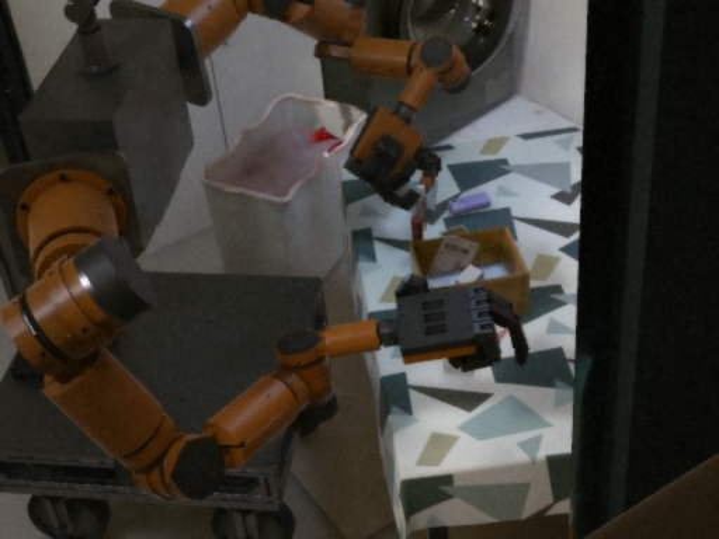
In the actual world, the point at x=405, y=319 is how far from the point at x=52, y=411 (metres)? Roughly is fine. Tell me briefly.

Roughly 0.8 meters.

How far is the point at x=52, y=411 from me, looking through this camera (metres)? Roughly is fine. Tell me briefly.

I'd estimate 2.4 meters.

what is distance of the point at x=138, y=219 to the camera
[metres] Roughly is fine. Tell me briefly.

About 2.0 meters from the camera.

If I'm looking through this camera, how far away is the point at x=21, y=360 (metres)? Roughly is fine. Tell me briefly.

Roughly 2.5 meters from the viewpoint.

Distance of the point at x=278, y=163 from the lens (metres)? Roughly is fine. Tell me briefly.

I'd say 3.1 meters.

Any idea how far the point at x=21, y=360 is from the point at x=138, y=219 (metres)? Roughly is fine. Tell me briefly.

They're about 0.6 meters apart.

